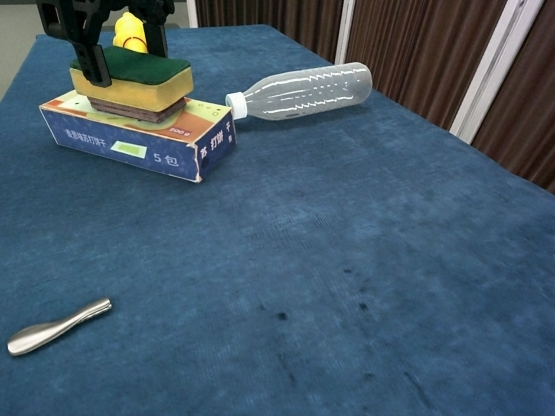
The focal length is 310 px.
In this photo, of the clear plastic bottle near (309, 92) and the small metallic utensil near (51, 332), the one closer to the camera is the small metallic utensil.
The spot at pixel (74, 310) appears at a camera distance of 8.9 inches.
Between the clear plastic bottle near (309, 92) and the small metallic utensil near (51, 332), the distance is 15.3 inches.
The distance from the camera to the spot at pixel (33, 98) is 19.1 inches.
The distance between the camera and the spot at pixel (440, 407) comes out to 7.5 inches.
